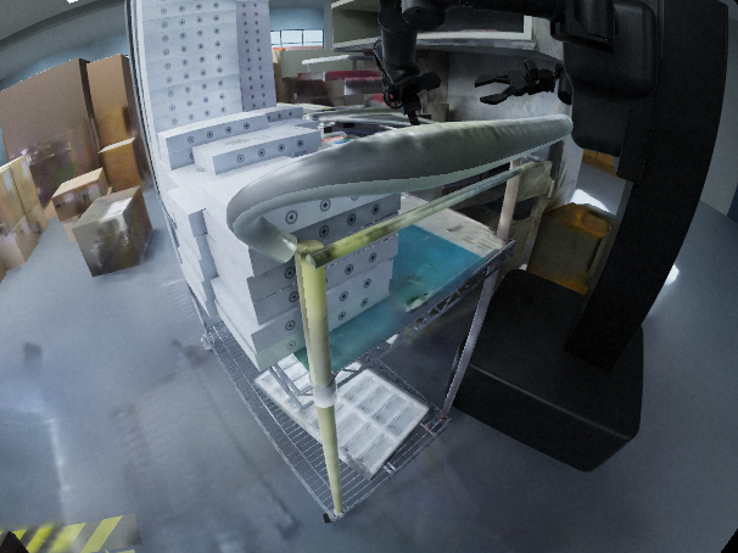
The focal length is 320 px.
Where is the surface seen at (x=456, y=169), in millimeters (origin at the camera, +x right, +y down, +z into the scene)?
(43, -51, 148)

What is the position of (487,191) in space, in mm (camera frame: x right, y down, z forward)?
(420, -293, 1065)

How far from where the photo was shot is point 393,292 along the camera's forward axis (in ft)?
1.427

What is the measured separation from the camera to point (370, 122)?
3.925ft

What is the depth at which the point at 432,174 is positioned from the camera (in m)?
0.140

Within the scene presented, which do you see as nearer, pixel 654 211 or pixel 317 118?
pixel 654 211

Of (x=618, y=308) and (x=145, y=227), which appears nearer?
(x=618, y=308)

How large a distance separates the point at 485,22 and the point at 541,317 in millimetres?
1455

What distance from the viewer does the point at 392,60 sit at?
602 mm

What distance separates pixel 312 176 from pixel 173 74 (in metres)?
0.581

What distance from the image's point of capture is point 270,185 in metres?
0.129

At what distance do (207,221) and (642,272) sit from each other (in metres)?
0.906

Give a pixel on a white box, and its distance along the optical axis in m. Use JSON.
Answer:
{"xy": [219, 150], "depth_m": 0.419}

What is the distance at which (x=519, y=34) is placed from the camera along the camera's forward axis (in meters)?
0.818

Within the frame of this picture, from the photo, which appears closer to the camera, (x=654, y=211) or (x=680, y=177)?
(x=680, y=177)

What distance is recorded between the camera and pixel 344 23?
1.695 metres

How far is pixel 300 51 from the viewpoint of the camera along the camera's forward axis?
5.944ft

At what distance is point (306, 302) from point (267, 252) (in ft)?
0.176
